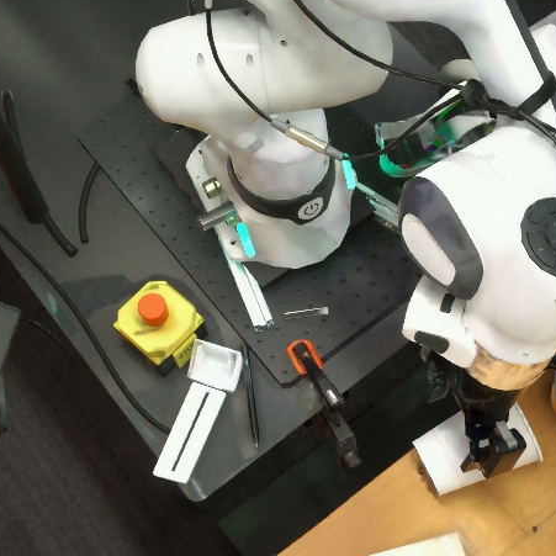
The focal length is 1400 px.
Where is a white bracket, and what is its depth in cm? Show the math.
Pixel: (211, 360)
Opposite edges: (178, 481), (221, 346)
Span in pixels = √((221 − 178)² + (481 − 346)²) = 142 px
True span ≈ 16.4 cm
Distance from the camera = focal length × true span ÷ span in pixels = 1400 × 16.4 ÷ 142 = 161.7 cm
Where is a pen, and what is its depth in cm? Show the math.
Pixel: (253, 424)
Opposite edges: (243, 345), (257, 448)
Span in pixels = √((257 − 243)² + (448 − 345)²) = 104 px
True span ≈ 12.8 cm
Distance from the camera = focal length × true span ÷ span in pixels = 1400 × 12.8 ÷ 104 = 172.3 cm
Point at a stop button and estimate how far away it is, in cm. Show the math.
Pixel: (168, 313)
Opposite edges: (135, 353), (187, 300)
Span in pixels = √((187 − 135)² + (353 − 300)²) = 74 px
True span ≈ 9.0 cm
Distance from the camera = focal length × true span ÷ span in pixels = 1400 × 9.0 ÷ 74 = 170.3 cm
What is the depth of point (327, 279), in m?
1.692
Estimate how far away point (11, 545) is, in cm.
233.9
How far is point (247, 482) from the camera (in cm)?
234.9
